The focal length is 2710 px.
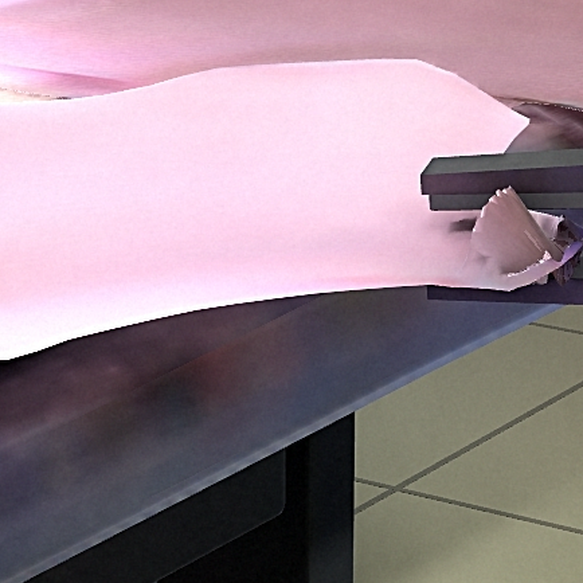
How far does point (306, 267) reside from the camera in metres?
0.453

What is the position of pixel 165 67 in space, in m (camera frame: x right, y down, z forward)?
(-0.032, -0.057, 0.692)

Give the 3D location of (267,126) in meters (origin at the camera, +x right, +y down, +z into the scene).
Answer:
(-0.005, -0.033, 0.549)

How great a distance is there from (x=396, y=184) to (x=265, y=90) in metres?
0.072

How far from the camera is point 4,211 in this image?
50.0cm

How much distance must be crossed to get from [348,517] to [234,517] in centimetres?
12.1

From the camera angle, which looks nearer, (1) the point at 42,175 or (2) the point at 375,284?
(2) the point at 375,284

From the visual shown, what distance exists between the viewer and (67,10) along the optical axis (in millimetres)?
768

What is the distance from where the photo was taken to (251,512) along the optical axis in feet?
3.395

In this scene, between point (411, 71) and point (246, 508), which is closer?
point (411, 71)

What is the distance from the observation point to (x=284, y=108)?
0.558 metres

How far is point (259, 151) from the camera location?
533 millimetres

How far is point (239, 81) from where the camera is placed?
57.3 centimetres

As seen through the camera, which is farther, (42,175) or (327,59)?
(327,59)

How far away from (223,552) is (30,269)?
27.17 inches

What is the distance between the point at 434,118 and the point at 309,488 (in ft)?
1.875

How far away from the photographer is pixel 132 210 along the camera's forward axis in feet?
1.626
